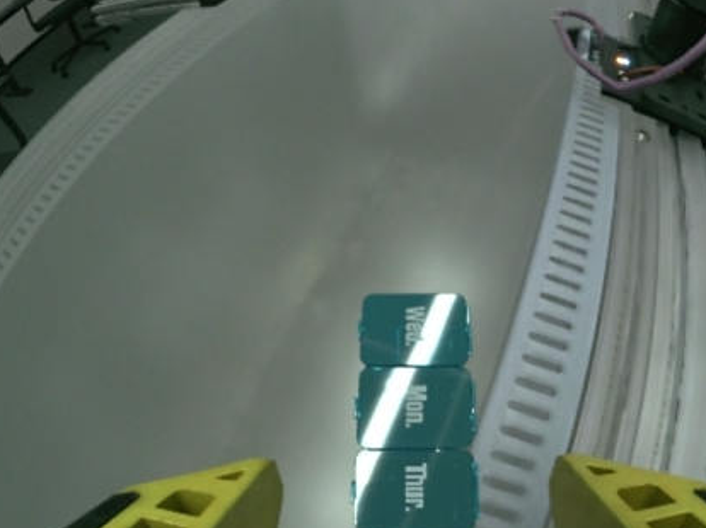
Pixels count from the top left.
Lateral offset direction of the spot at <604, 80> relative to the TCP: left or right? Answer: right
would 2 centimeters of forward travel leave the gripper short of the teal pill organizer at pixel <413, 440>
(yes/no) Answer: Yes
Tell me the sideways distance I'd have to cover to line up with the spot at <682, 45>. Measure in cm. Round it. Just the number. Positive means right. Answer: 22
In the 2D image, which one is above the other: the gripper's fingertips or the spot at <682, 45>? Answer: The spot at <682, 45>
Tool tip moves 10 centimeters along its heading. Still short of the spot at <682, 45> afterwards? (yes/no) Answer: Yes
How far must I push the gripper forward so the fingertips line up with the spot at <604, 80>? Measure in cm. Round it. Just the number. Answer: 21
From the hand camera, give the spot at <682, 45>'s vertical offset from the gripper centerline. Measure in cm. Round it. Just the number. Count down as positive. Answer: -17
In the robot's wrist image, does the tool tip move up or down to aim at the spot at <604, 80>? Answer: up
